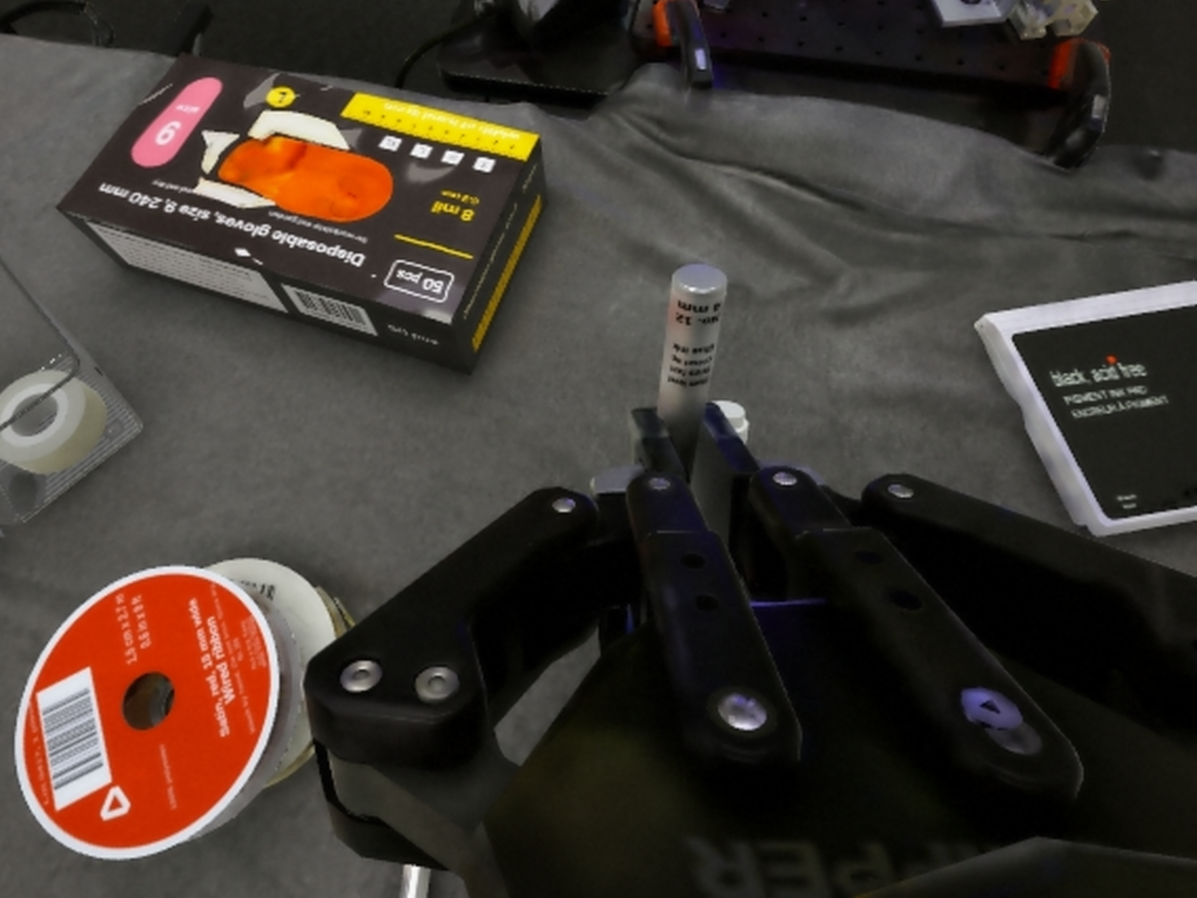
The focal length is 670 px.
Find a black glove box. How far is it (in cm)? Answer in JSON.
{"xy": [324, 221], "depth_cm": 35.7}
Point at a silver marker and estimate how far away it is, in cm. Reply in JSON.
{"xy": [685, 403], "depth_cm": 15.1}
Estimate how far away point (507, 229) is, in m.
0.368
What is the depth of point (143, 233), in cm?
36.1
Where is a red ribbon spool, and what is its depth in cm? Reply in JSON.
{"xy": [89, 796], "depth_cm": 24.1}
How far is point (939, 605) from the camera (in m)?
0.085
